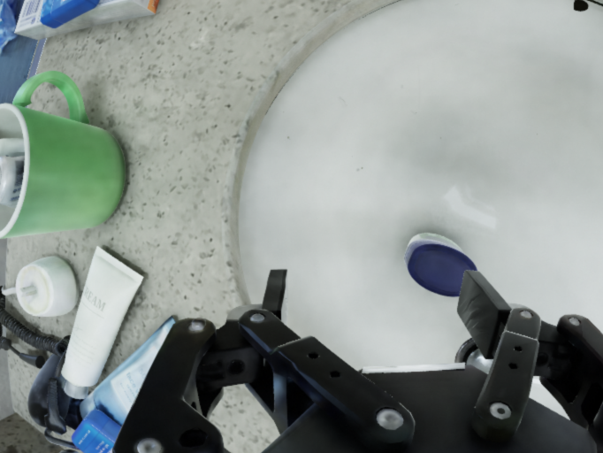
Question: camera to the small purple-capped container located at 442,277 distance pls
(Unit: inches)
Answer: 10.4 in from the camera.

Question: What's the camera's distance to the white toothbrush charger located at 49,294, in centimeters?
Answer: About 23.3 cm from the camera.

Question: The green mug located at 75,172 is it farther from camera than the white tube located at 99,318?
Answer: no

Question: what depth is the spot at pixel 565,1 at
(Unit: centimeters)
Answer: Estimated at 19.7 cm.

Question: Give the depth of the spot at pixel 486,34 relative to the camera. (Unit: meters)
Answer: Approximately 0.248 m.

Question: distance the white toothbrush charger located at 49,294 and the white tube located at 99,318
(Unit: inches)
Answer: 1.9 in

